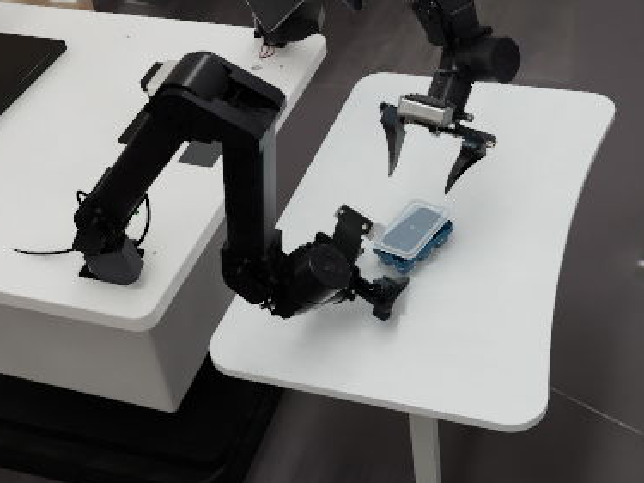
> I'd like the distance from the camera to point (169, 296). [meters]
1.21 m
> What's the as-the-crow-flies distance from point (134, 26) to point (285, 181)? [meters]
0.84 m
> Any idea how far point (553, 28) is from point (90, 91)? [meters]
1.79 m
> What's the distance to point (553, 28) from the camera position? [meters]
2.91 m
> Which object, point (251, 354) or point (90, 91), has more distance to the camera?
Point (90, 91)
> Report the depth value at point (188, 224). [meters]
1.30 m
